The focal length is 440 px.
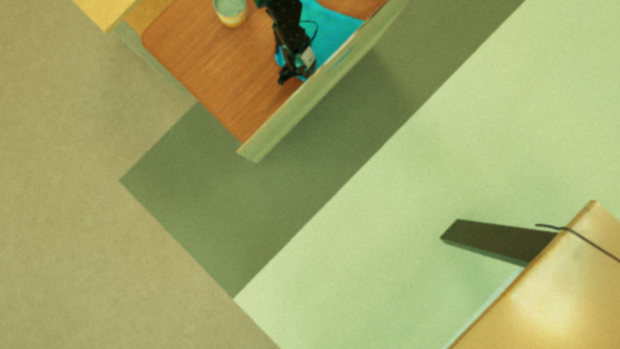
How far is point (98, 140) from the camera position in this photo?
1575 millimetres

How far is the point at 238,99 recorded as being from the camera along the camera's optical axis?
2.903ft

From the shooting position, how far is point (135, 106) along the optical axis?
5.202 ft

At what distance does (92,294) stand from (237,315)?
0.530 meters

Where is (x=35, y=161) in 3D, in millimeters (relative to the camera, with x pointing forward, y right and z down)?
(1566, -1020, -46)

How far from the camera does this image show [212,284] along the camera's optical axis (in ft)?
5.076

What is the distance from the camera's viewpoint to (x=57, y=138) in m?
1.573

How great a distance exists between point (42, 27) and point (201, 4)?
108.1 centimetres

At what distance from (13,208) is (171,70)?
1103 mm

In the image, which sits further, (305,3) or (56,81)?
(56,81)

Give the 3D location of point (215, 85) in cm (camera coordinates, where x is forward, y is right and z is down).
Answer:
(88.6, -19.6, -18.2)

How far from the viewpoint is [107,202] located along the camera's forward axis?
1561mm

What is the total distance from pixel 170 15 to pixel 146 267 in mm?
979

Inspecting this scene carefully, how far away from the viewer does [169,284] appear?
1545 mm

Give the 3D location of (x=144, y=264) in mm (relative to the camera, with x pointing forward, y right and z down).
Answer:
(1548, -599, 322)

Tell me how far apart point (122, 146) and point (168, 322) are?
0.658 meters

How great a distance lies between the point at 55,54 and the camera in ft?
5.231

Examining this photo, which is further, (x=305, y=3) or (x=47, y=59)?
(x=47, y=59)

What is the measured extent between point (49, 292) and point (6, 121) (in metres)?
0.657

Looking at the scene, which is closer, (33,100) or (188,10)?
(188,10)

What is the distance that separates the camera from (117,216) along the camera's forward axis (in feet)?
5.111
